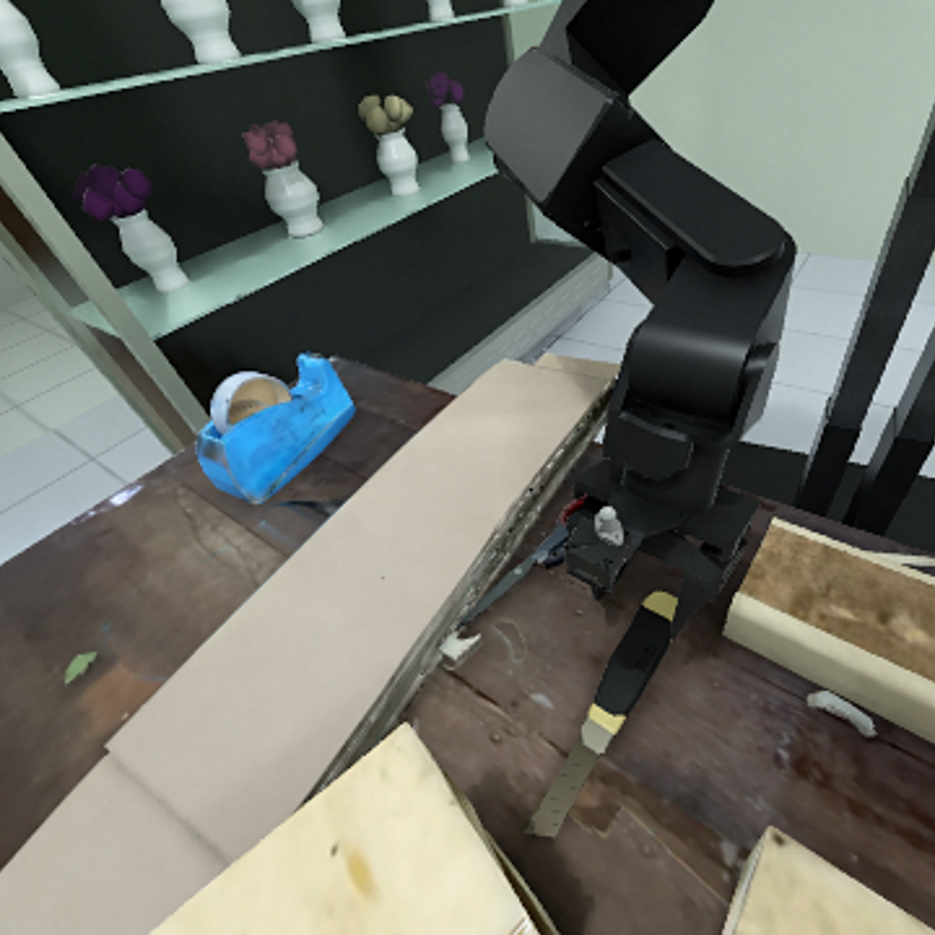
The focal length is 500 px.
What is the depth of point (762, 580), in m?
0.374
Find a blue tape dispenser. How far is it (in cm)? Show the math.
Location: (235, 461)
Edges: (213, 481), (339, 380)
Apparent size = √((339 - 213)² + (481 - 380)²) = 161 px
Real size ≈ 19.1 cm
Distance = focal length × real size / apparent size = 500 × 19.1 / 161 = 59.3 cm
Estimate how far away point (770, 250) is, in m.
0.252
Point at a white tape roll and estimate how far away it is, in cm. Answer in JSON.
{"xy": [248, 388], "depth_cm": 58.1}
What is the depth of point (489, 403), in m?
0.606
